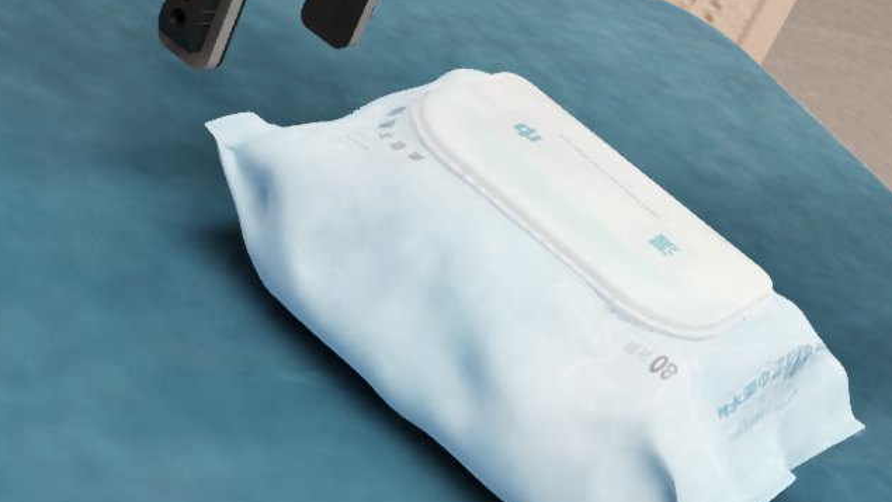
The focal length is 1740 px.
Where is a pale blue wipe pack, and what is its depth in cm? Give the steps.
Location: (488, 284)
Edges: (323, 122), (768, 501)
Size in pixels = √((768 - 323)² + (501 - 122)²) = 585 px
Physical size ≈ 17.0 cm
Distance from the camera = focal length × physical size / size in pixels = 1740 × 17.0 / 585 = 50.6 cm
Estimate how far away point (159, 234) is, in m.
0.533
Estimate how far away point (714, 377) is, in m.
0.491
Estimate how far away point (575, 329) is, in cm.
47.6
